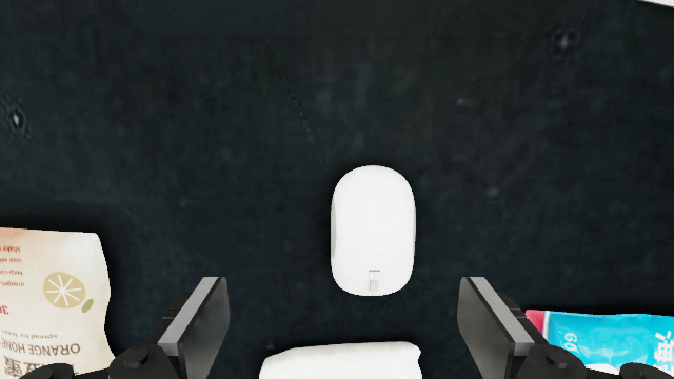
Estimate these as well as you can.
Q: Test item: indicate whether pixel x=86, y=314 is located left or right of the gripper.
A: left
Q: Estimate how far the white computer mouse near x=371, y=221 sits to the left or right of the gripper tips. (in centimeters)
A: 2.0 centimeters to the right
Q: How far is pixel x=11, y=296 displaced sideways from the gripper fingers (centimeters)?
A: 23.8 centimeters to the left
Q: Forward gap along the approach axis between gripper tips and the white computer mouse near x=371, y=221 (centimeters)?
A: 9.9 centimeters
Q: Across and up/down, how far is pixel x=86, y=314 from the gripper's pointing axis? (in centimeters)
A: 19.3 centimeters to the left, 9.1 centimeters down
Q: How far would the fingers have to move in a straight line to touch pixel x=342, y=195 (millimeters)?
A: 111 millimeters
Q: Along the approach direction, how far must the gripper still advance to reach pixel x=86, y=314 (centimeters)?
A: 11.4 centimeters
